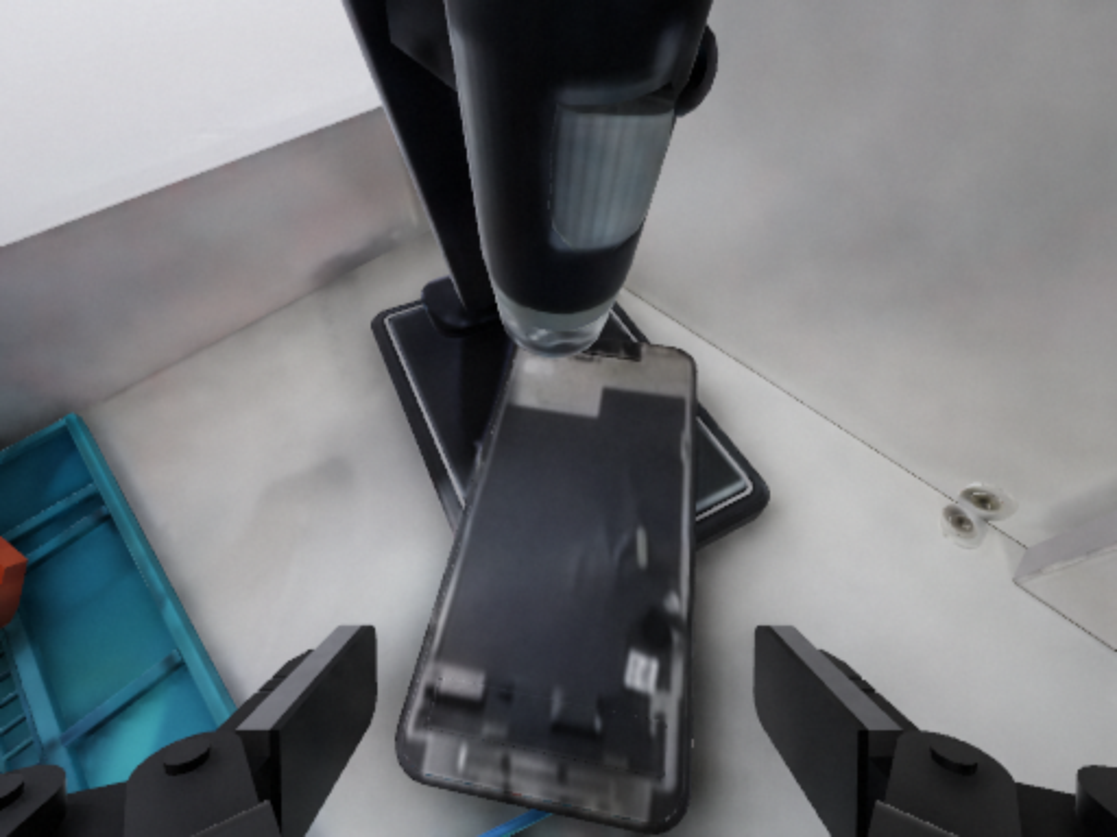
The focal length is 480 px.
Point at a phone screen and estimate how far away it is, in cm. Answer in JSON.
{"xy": [498, 672], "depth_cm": 12.1}
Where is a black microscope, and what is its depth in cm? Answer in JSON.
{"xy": [603, 94], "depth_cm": 5.4}
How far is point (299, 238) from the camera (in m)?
0.200
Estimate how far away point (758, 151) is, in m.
0.142
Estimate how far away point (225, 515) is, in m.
0.157
